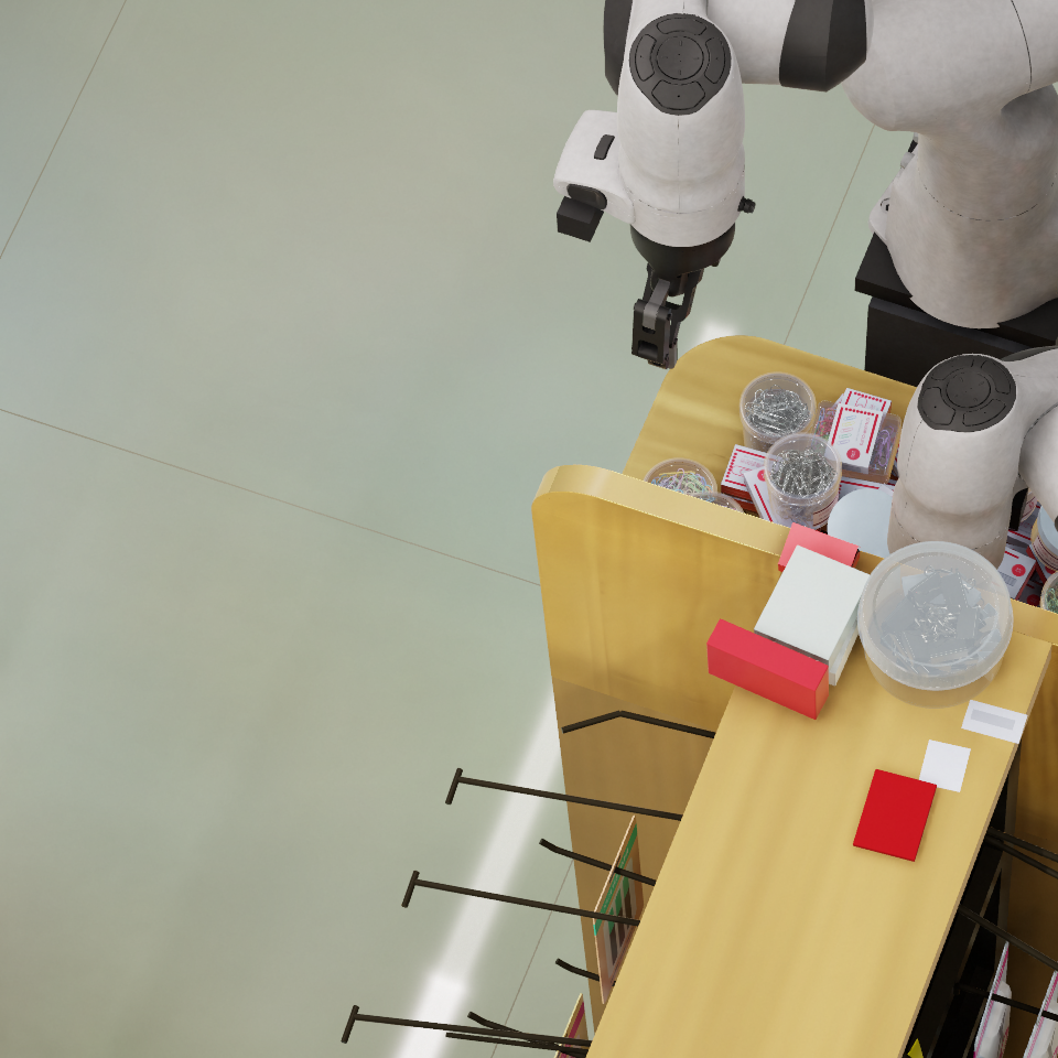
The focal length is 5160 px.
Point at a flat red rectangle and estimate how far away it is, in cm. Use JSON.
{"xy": [892, 824], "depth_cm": 360.4}
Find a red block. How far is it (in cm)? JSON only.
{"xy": [781, 669], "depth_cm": 360.8}
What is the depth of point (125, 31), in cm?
541.0
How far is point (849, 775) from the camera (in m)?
3.626
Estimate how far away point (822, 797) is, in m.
3.619
